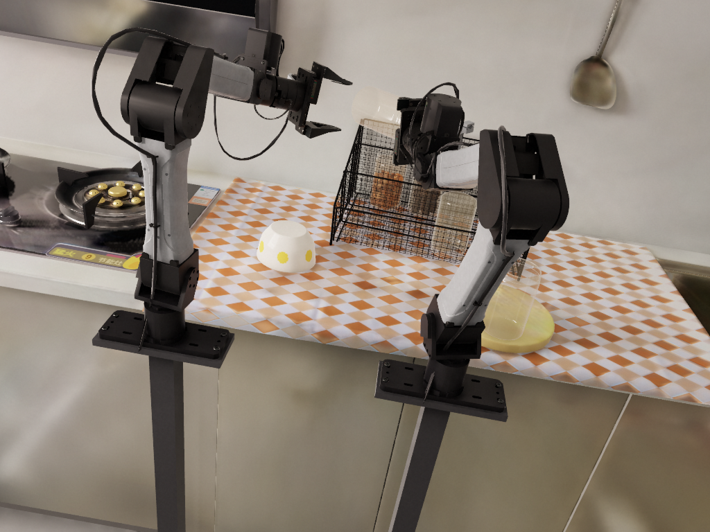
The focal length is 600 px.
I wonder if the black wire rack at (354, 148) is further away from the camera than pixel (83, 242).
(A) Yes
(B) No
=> (A)
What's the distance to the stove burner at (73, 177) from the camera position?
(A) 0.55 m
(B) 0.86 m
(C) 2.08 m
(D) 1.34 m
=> (D)
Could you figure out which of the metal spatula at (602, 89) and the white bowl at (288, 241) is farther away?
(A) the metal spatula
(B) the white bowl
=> (A)
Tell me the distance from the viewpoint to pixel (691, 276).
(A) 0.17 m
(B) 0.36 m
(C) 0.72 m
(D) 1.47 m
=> (D)
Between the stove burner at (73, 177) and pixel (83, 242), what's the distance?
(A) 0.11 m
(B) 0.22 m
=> (B)
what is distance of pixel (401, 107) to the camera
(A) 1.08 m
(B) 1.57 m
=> (A)
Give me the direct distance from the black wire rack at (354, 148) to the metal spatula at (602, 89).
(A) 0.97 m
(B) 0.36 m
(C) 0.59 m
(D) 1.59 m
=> (C)
